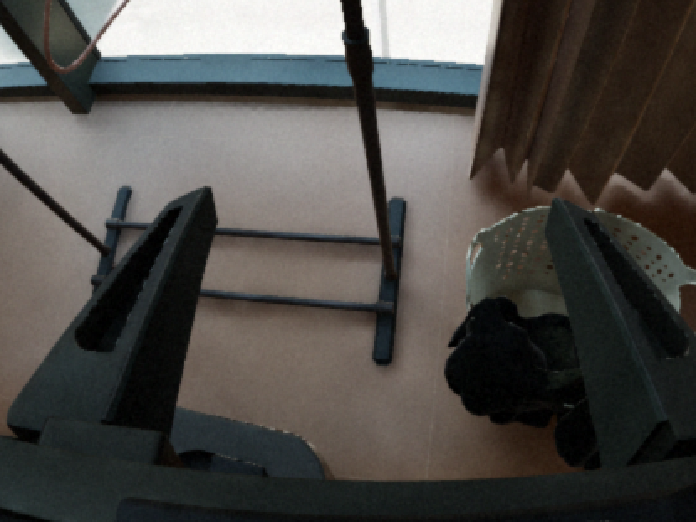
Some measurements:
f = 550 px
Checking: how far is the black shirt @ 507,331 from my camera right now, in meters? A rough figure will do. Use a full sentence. The distance between the lens and the black shirt @ 507,331 is 0.8m.
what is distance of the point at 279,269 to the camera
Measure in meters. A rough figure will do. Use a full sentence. The camera is separated from the point at 279,269 by 1.2m.
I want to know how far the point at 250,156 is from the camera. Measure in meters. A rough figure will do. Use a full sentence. The distance between the lens and the point at 250,156 is 1.3m.
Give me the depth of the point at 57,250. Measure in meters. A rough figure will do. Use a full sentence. From the viewpoint of this photo, the point at 57,250 is 1.3m away.
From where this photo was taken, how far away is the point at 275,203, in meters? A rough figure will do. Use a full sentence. In this image, the depth of the point at 275,203 is roughly 1.3m.
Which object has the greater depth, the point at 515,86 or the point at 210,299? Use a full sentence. Of the two, the point at 515,86 and the point at 210,299, the farther is the point at 210,299.
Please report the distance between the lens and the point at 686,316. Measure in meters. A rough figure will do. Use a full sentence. In camera coordinates, the point at 686,316 has a depth of 1.1m.
